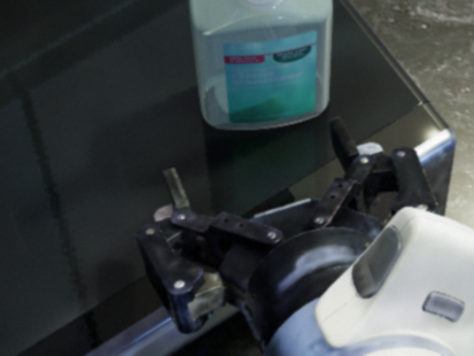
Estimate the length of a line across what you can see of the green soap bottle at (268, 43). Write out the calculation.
Real size ≈ 7.4 cm
Endpoints: (194, 51), (331, 38)
Size in the image = √((331 - 194)² + (51 - 38)²) = 138 px
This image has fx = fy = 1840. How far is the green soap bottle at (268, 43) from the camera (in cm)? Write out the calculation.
Depth = focal length × real size / size in the image = 1840 × 7.4 / 138 = 98.7 cm
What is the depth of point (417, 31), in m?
1.50
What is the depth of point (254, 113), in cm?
104.9
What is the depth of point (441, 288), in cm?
81.1
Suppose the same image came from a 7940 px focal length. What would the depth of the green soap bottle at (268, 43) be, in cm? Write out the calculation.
Depth = focal length × real size / size in the image = 7940 × 7.4 / 138 = 425.8 cm
